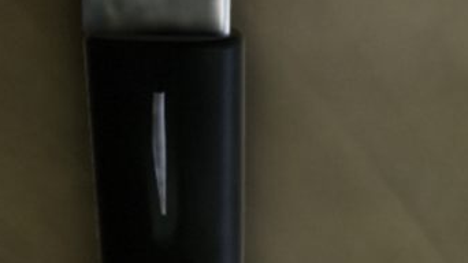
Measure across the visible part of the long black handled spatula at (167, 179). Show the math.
Physical size ~ 2.6 cm
Edges: (93, 180), (244, 178)
Apparent size = sqrt((244 - 93)**2 + (180 - 178)**2) = 151 px
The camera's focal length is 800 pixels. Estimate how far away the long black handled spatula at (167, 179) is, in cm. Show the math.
Distance = focal length * physical size / apparent size = 800 * 2.6 / 151 = 13.8 cm
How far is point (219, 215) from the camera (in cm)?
13.6
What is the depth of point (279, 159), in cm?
14.7
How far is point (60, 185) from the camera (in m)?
0.161
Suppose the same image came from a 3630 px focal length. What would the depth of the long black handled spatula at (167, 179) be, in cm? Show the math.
Distance = focal length * physical size / apparent size = 3630 * 2.6 / 151 = 62.5 cm
